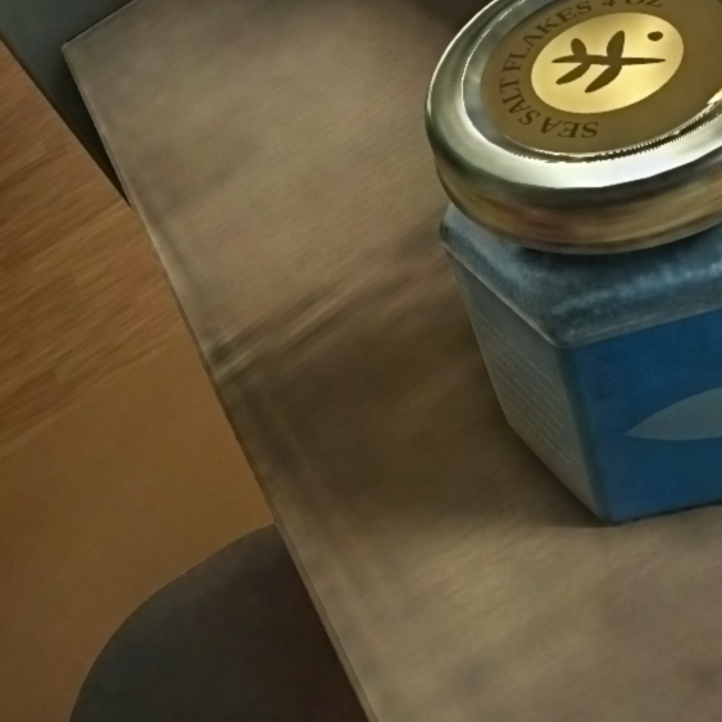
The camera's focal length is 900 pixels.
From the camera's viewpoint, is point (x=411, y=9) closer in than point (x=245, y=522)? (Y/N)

Y

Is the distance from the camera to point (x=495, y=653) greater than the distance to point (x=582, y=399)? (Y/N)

Y

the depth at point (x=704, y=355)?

12.2 cm.

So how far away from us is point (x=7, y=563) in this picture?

Its depth is about 144.0 cm.

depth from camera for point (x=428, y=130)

About 11.8 cm.

